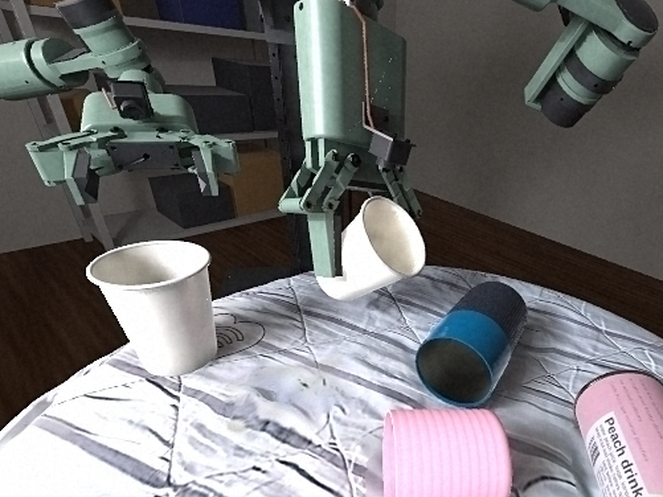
How much distance separates the camera from the white paper cup @ 379,246? I need it in mm. Tell me briefly.

Looks like 384 mm.

What's the depth of the pink plastic cup @ 417,465 in this frame? I need it in mm. Tell me briefly.

The camera is 178 mm from the pink plastic cup @ 417,465.

Is the spot at pixel 285,181 set back farther from the camera than the spot at pixel 490,335? True or false?

true

Compared with the spot at pixel 563,99, is the spot at pixel 298,50 closer to the camera? True or false?

true

